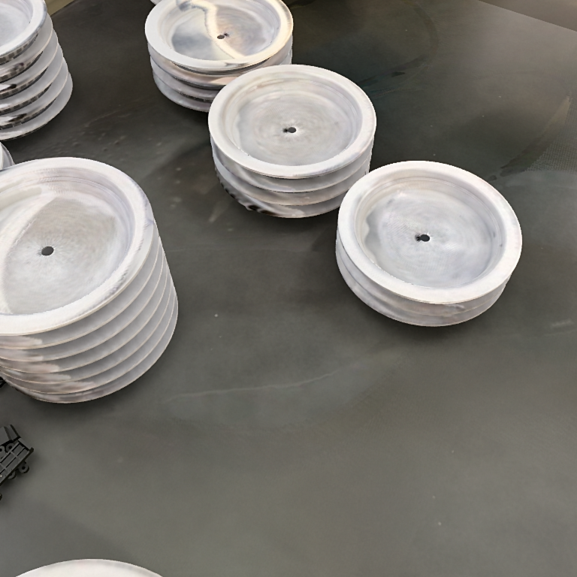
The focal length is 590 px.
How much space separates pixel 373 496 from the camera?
1.615ft

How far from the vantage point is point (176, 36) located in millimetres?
745

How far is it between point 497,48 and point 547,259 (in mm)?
386

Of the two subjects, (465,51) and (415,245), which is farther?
(465,51)

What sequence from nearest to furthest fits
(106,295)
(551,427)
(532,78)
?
(106,295) < (551,427) < (532,78)

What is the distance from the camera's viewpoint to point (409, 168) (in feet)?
2.00

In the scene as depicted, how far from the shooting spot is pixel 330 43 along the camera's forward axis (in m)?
0.86

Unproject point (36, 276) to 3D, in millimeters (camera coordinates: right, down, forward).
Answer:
(-198, -9, 458)

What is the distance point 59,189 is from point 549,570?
51.0 centimetres

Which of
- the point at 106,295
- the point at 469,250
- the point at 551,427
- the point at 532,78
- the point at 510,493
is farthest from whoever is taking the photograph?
the point at 532,78

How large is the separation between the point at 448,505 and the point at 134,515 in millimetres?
261

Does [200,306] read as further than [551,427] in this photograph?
Yes

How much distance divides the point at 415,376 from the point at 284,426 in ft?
0.44

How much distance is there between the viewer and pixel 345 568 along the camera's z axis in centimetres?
46.1

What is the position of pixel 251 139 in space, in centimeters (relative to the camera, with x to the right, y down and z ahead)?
(-4.0, -16.2, 63.6)

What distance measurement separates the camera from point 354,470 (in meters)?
0.50

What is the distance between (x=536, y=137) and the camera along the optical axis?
74.4 cm

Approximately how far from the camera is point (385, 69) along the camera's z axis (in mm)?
823

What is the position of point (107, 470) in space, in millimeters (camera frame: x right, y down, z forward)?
(-156, 157, 504)

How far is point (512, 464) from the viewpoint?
507 mm

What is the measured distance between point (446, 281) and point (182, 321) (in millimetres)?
262

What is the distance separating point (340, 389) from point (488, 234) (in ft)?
0.71

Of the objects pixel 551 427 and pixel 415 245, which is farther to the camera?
pixel 415 245
